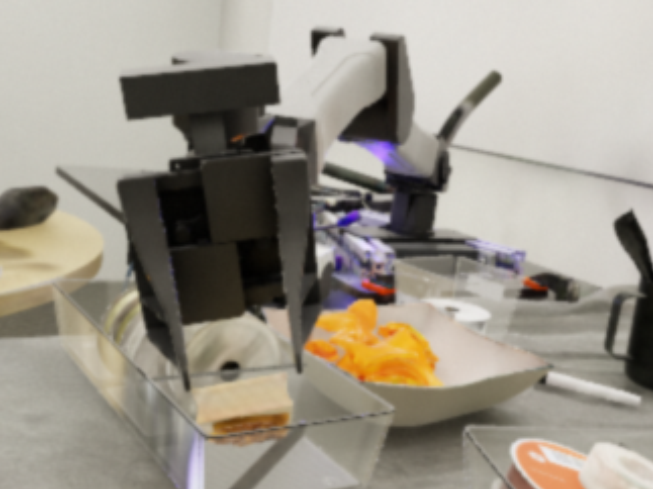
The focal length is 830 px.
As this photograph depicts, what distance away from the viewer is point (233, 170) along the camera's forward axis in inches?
18.98

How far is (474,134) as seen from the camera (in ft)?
7.049

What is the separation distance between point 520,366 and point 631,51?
1.252 metres

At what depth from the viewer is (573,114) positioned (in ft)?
6.051

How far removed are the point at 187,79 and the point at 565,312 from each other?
26.78 inches

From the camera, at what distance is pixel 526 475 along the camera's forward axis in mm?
429

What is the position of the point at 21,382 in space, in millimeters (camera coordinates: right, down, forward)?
(-231, 106, 636)

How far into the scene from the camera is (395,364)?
60.2 cm

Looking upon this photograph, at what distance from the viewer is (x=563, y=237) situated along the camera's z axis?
1.870m

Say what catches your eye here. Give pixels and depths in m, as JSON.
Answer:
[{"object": "wooden block stamp", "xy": [263, 403], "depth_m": 0.432}]

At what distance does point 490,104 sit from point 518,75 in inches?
4.59

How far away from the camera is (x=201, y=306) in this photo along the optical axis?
51.0cm

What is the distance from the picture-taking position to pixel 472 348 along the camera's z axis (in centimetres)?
70.7

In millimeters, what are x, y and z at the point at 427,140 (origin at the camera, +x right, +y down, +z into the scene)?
(129, -132, 1050)
